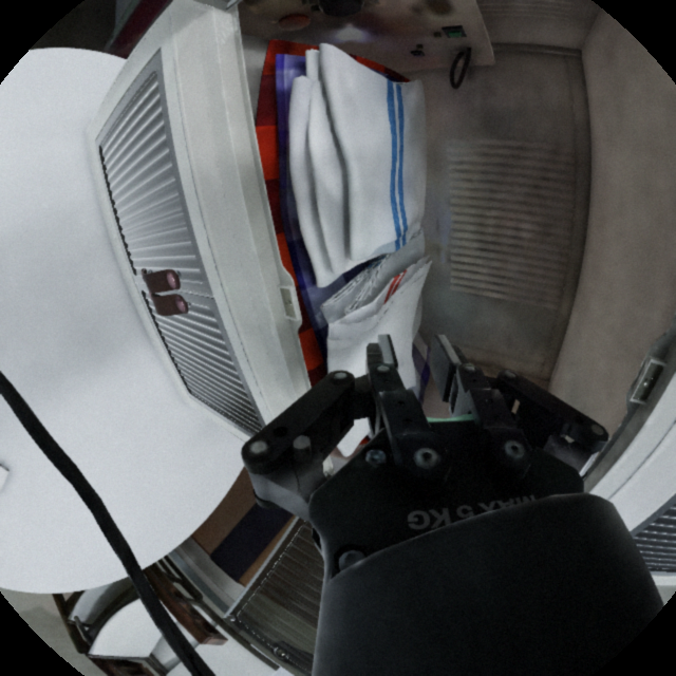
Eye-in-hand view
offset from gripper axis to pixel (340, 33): Left by 1.7 in; up by 9.4 in.
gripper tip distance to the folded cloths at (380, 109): 6.2 in.
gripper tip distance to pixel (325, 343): 4.1 in.
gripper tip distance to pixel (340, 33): 10.0 in.
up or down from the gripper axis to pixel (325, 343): Down.
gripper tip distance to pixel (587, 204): 11.8 in.
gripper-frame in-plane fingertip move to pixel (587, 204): Right by 9.5 in; up by 4.9 in.
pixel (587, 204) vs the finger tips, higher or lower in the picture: Higher.
